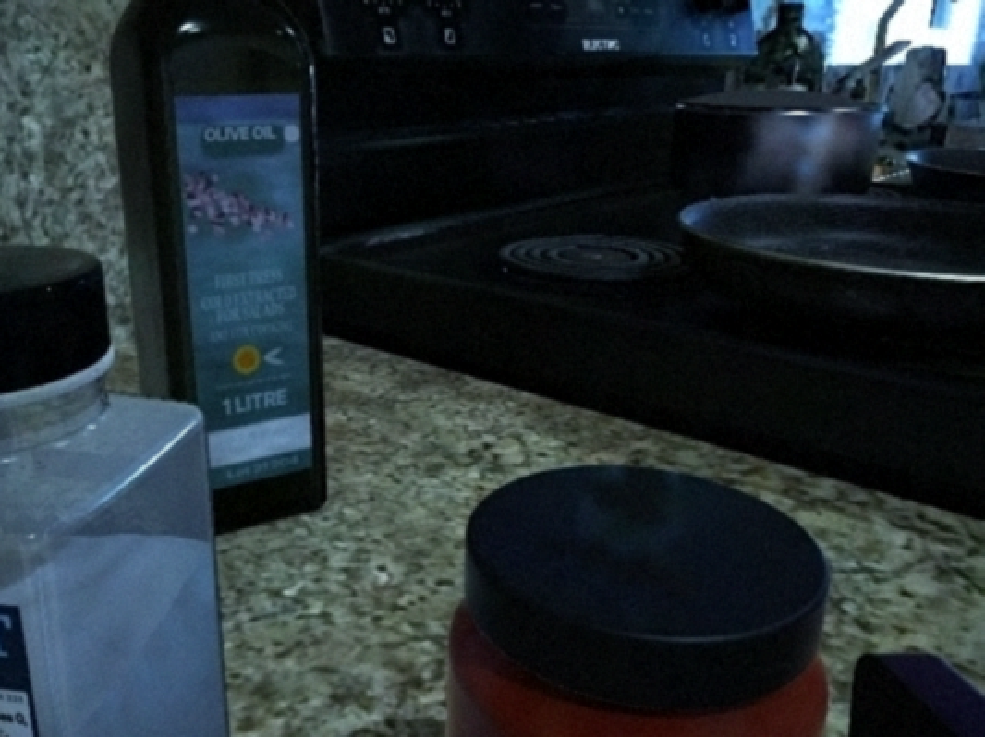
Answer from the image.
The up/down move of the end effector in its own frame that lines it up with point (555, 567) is 1.4 centimetres down.
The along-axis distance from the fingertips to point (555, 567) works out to 6.3 centimetres.
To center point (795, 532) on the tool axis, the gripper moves 7.7 centimetres to the right and 1.2 centimetres down.
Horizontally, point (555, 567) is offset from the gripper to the right.
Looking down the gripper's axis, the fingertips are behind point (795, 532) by 7.5 centimetres.
